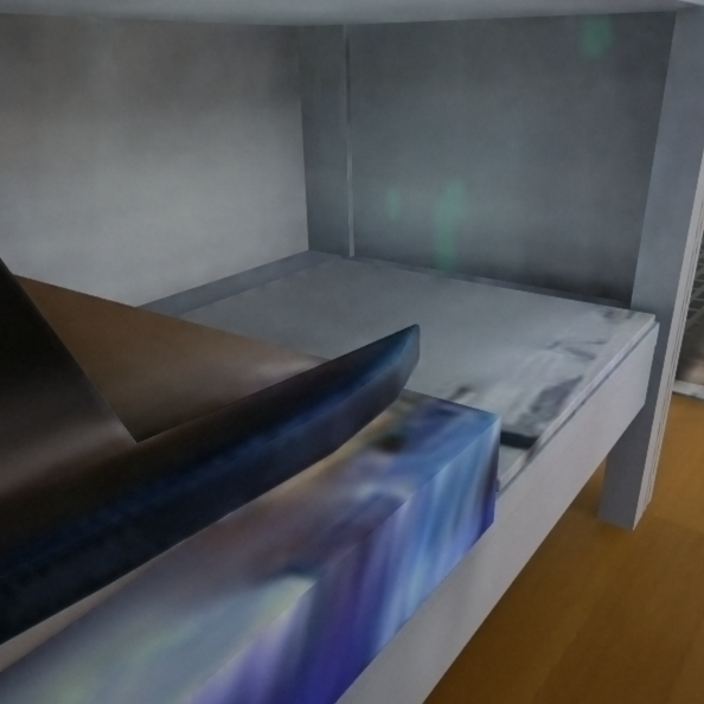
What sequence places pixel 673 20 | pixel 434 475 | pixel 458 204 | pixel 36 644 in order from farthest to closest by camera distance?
pixel 458 204, pixel 673 20, pixel 434 475, pixel 36 644

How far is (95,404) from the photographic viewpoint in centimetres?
15.1

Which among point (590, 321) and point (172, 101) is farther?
point (172, 101)

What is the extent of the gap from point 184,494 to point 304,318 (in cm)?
30.8

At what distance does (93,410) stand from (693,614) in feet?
1.300

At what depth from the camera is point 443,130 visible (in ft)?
1.658

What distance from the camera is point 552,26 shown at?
439 millimetres

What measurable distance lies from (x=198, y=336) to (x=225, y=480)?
0.107m

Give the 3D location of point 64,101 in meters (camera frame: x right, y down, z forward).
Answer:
(-0.164, -0.142, 0.407)

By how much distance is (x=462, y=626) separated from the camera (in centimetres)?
25.6

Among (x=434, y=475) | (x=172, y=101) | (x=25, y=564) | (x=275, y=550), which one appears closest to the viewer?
(x=25, y=564)

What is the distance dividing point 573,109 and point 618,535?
11.46 inches

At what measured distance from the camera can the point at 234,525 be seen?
16.6cm

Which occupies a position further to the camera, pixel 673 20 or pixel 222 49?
pixel 222 49

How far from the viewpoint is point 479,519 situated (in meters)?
0.219

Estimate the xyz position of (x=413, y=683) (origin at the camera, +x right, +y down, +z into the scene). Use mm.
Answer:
(21, 112, 228)

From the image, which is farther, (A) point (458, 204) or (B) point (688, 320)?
(B) point (688, 320)

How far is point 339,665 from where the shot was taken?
0.163m

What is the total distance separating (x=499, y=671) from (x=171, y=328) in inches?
10.61

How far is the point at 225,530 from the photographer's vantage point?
165mm

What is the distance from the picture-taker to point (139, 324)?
24.1cm

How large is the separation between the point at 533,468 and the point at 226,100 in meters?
0.356

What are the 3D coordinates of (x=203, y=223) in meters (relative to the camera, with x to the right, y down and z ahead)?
(-0.107, -0.092, 0.508)
